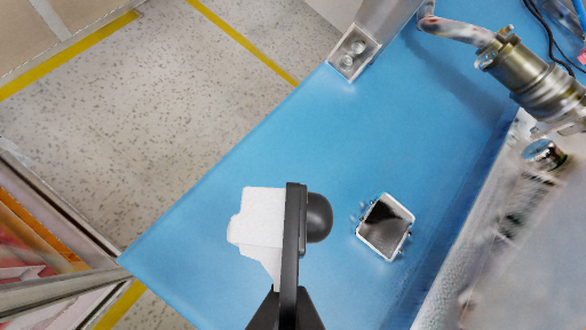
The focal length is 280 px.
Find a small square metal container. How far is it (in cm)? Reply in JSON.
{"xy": [385, 233], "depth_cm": 28.9}
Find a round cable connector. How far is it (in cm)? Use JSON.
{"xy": [530, 89], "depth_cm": 25.4}
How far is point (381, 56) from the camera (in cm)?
31.5
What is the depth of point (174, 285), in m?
0.201
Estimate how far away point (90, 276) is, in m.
0.545
